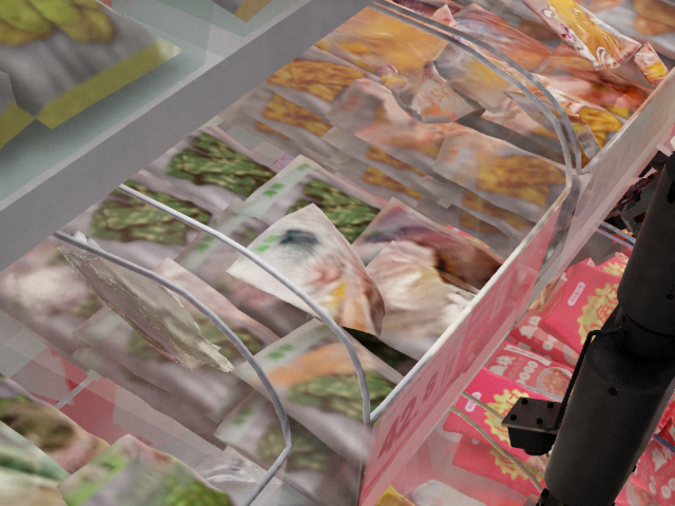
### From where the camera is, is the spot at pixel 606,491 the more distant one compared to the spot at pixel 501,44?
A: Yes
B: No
B

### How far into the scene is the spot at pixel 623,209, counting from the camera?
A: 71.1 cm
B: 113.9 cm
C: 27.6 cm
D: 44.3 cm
B

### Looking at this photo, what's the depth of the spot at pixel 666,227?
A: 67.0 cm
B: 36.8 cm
A

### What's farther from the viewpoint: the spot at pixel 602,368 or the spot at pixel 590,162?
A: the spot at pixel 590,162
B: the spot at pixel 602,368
A

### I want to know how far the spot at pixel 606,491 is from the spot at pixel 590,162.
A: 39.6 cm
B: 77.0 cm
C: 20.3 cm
C

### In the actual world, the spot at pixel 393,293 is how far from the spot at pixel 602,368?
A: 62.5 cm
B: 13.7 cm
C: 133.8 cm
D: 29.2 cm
B

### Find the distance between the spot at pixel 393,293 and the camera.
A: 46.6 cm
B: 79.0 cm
B

